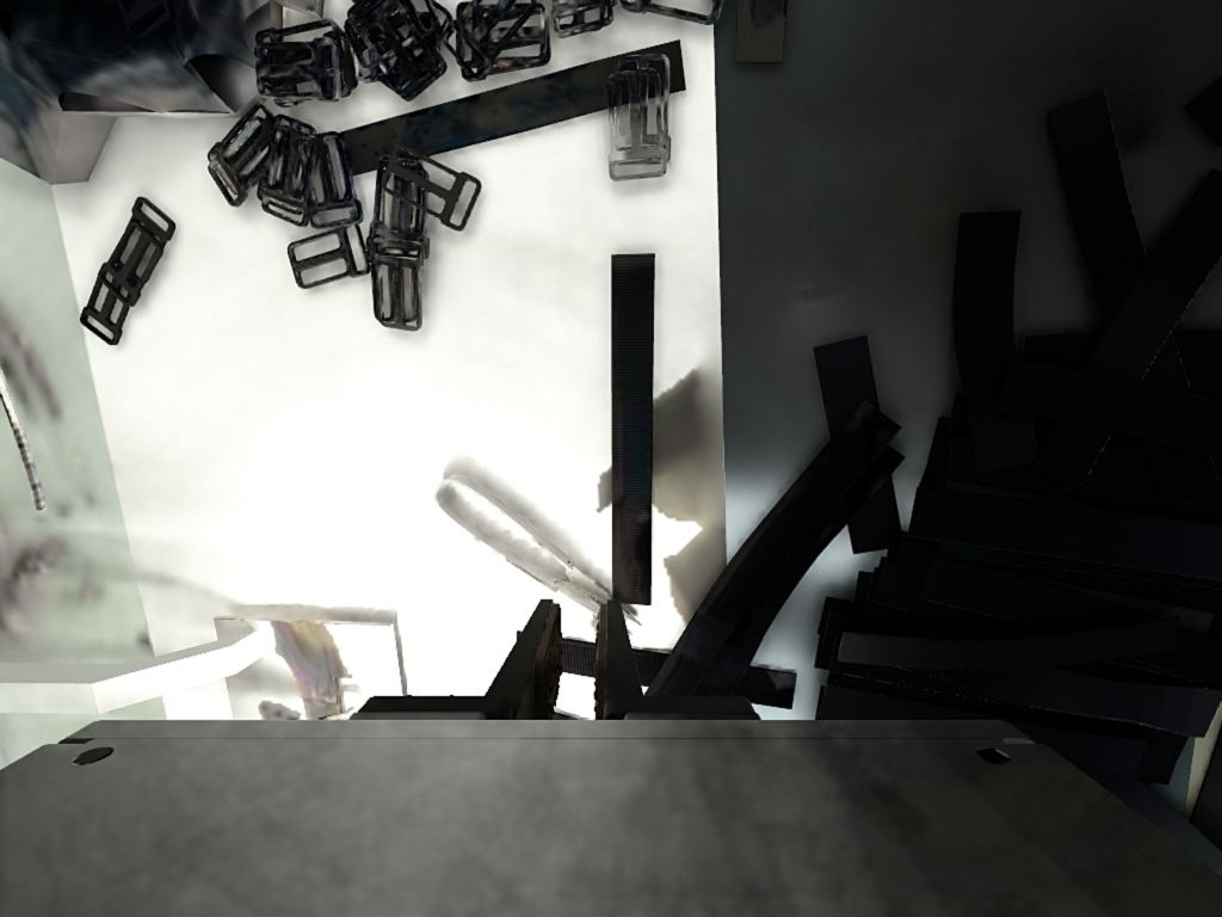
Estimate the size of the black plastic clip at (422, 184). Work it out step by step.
Physical size ≈ 3.5 cm
Opposite edges: (386, 168), (473, 207)
Size in pixels = sqrt((473 - 386)^2 + (207 - 168)^2) = 95 px
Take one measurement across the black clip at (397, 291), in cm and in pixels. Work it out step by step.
Physical size ≈ 3.5 cm
Opposite edges: (397, 240), (397, 328)
Size in pixels = 328 - 240 = 88 px
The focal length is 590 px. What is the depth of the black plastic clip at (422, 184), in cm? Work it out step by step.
Distance from the camera = focal length * physical size / size in pixels = 590 * 3.5 / 95 = 21.7 cm
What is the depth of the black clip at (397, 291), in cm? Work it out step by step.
Distance from the camera = focal length * physical size / size in pixels = 590 * 3.5 / 88 = 23.5 cm
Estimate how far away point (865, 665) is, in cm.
23.1
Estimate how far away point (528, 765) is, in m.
0.082
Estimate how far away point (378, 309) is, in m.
0.248
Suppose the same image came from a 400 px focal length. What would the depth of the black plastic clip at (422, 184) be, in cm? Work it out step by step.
Distance from the camera = focal length * physical size / size in pixels = 400 * 3.5 / 95 = 14.7 cm
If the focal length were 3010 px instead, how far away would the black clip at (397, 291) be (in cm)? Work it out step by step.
Distance from the camera = focal length * physical size / size in pixels = 3010 * 3.5 / 88 = 119.7 cm
